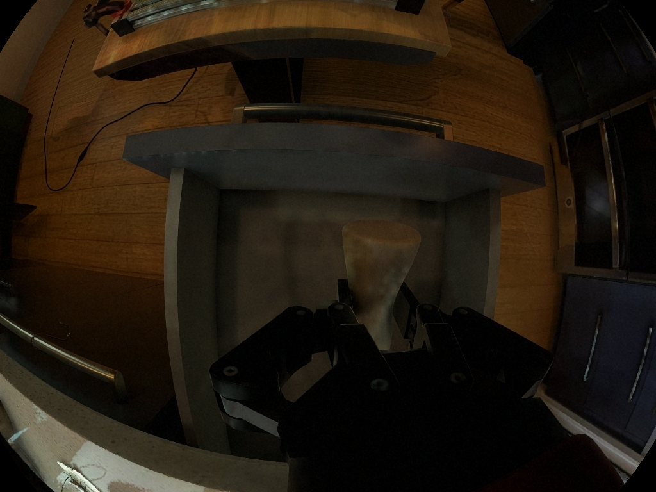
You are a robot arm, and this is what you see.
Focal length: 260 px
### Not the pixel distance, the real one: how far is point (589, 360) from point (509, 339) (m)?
approx 1.412 meters

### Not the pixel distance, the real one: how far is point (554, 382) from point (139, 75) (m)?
approx 2.026 meters

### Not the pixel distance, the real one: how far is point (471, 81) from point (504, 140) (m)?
approx 0.359 meters

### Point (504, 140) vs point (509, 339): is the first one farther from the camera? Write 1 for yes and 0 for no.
1

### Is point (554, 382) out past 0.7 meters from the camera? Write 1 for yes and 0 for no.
1

